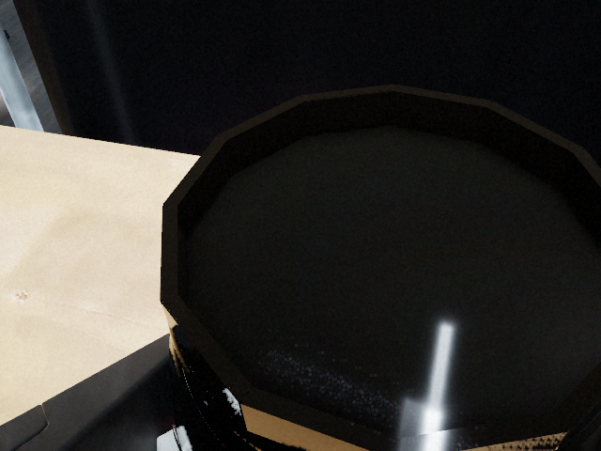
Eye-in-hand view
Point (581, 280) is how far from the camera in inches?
3in
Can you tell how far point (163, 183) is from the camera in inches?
15in
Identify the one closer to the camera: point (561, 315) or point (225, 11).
point (561, 315)
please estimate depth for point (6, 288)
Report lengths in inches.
13in
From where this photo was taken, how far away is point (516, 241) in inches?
3in
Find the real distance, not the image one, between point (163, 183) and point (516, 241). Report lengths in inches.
13in
